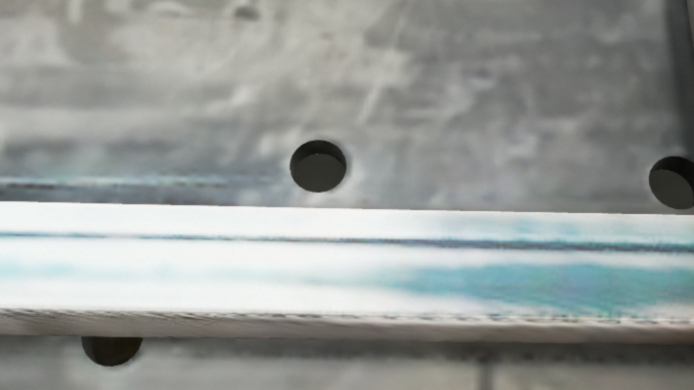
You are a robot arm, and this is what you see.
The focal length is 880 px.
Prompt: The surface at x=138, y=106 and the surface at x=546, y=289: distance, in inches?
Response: 5.0 in.

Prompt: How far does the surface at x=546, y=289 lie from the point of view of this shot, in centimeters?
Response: 20.6 cm.

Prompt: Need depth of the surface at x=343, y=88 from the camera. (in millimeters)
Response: 256 mm.

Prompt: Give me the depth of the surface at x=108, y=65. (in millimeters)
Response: 259 mm.

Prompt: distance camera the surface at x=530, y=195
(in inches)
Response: 9.6 in.

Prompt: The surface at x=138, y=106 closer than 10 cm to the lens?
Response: No.

